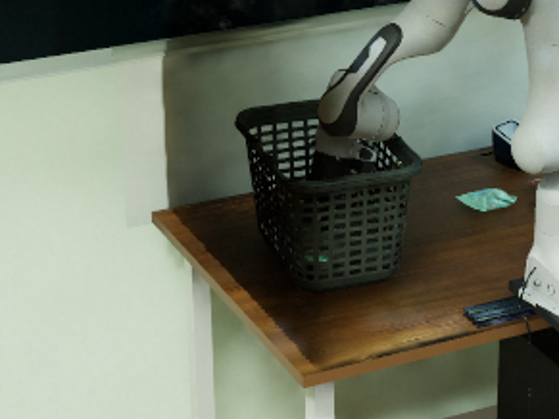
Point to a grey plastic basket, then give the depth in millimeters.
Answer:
(354, 252), 3926 millimeters

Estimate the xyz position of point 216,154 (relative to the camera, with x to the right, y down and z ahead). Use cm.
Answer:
(-14.3, -12.4, 420.9)

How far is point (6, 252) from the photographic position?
4101 millimetres

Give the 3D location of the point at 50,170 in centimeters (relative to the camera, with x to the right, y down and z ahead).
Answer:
(-49.5, -8.6, 406.4)

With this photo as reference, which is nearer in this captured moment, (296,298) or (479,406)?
(296,298)

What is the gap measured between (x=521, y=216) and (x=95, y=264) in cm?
96.3

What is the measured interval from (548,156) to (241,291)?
72.8 cm

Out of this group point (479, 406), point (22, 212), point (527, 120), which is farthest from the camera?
point (479, 406)

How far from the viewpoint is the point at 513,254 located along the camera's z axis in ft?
12.998

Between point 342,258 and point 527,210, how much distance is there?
0.595m

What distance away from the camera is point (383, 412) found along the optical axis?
4688mm

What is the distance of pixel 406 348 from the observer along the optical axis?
360.4 centimetres

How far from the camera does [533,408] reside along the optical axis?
432.0 cm

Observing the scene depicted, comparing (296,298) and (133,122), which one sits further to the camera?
(133,122)

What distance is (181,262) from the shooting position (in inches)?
168.68

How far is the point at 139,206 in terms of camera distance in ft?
13.726

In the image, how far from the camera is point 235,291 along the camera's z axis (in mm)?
3841

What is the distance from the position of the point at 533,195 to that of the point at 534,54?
763 mm
